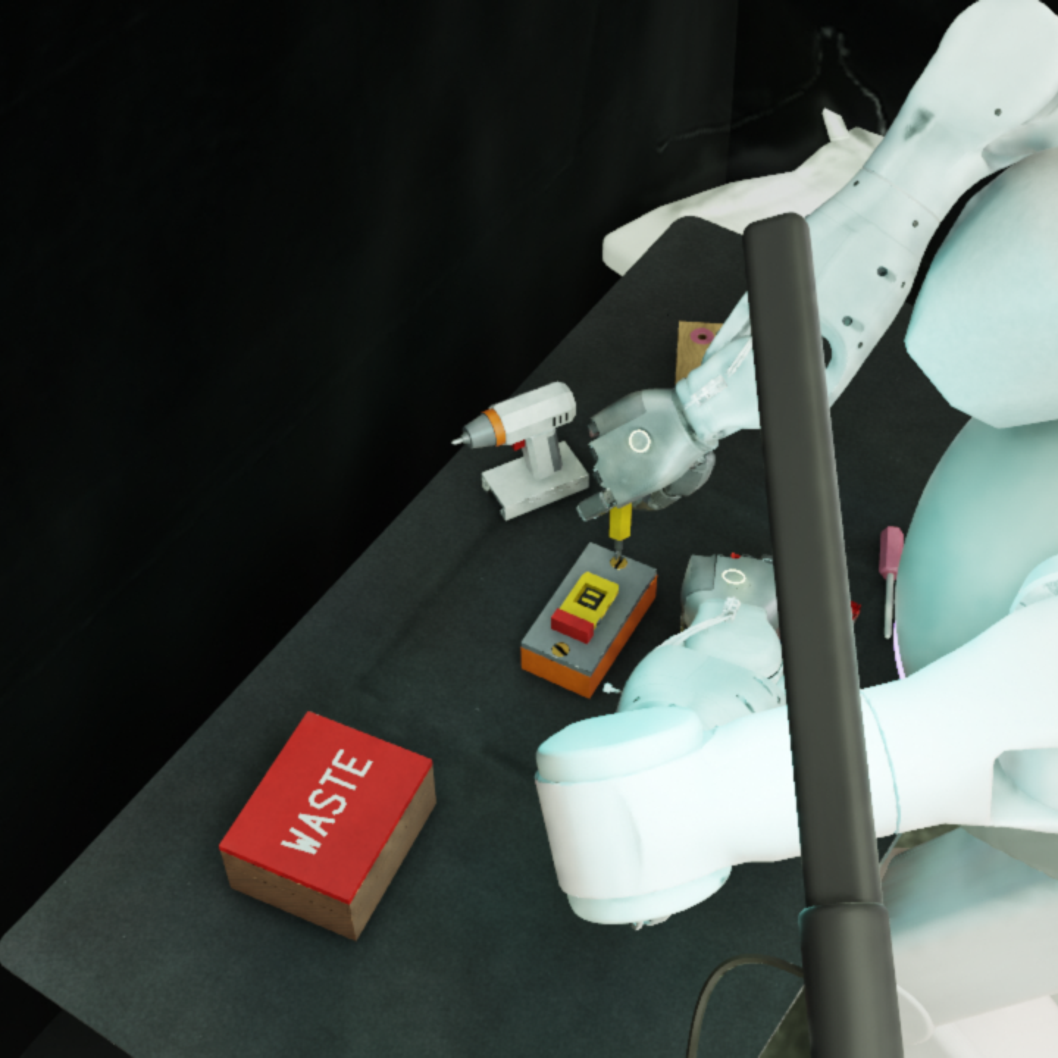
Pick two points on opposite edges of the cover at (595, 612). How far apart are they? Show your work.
Real span ≈ 7.6 cm
Endpoints: (558, 588), (621, 629)
Apparent span = √((621 - 558)² + (629 - 588)²) = 75 px
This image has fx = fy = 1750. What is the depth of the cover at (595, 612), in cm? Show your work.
Distance from the camera = focal length · real span / apparent span = 1750 · 7.6 / 75 = 177.3 cm
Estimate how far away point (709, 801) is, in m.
1.03
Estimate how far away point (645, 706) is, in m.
1.19
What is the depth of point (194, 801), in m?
1.58
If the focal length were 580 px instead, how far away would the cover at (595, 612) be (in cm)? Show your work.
Distance from the camera = focal length · real span / apparent span = 580 · 7.6 / 75 = 58.8 cm
